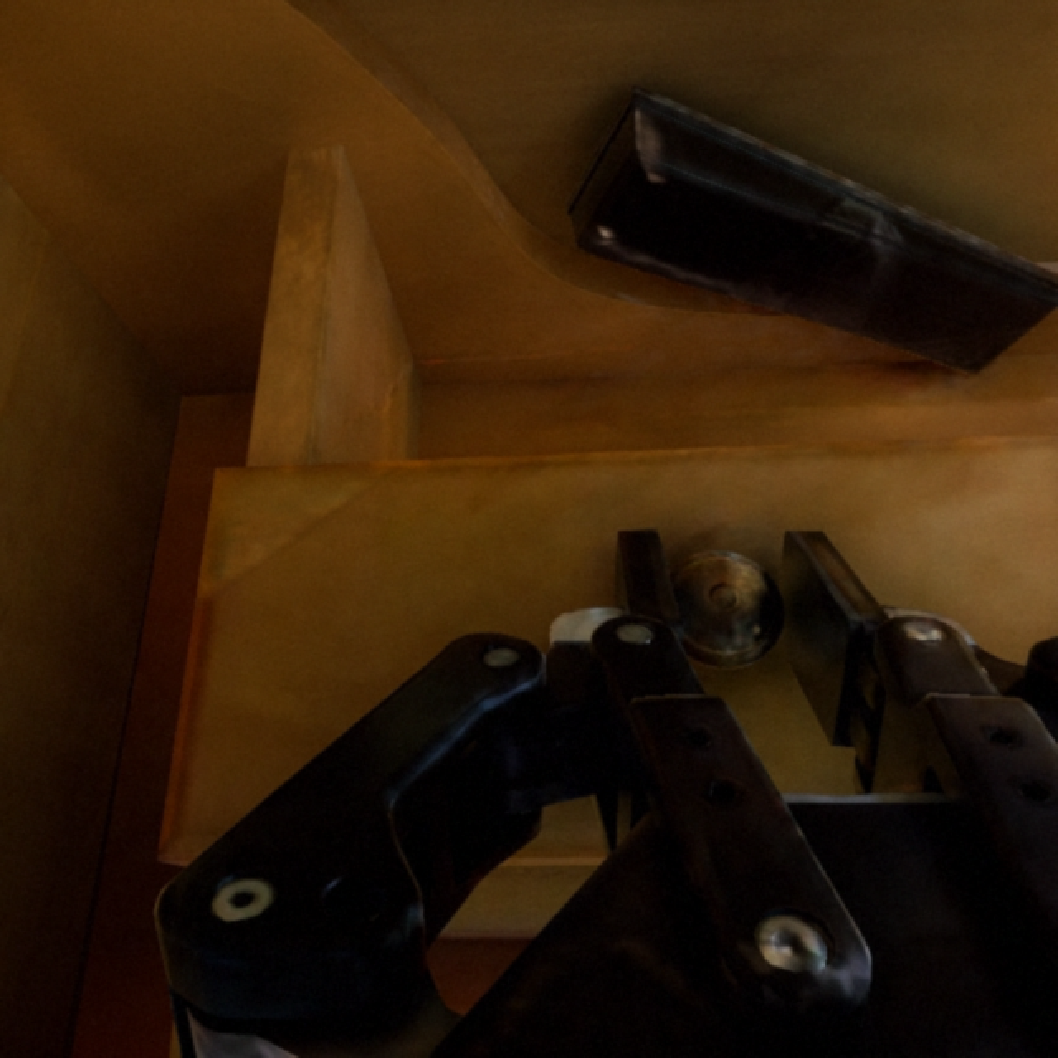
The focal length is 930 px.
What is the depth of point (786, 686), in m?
0.174
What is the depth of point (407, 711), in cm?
11.0
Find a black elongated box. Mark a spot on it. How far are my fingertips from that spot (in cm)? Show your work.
Where the fingertips would meet: at (715, 578), depth ≈ 17.2 cm
Black elongated box: at (714, 174), depth ≈ 29.8 cm
Ahead = object depth - fingertip depth = 29.8 - 17.2 = 12.6 cm
Right of the fingertips ≈ 2.5 cm
Down from the fingertips ≈ -12.2 cm
Total distance = sqrt(ahead^2 + right^2 + down^2) = sqrt(12.6^2 + 2.5^2 + (-12.2)^2) = 17.7 cm
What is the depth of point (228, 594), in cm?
19.1
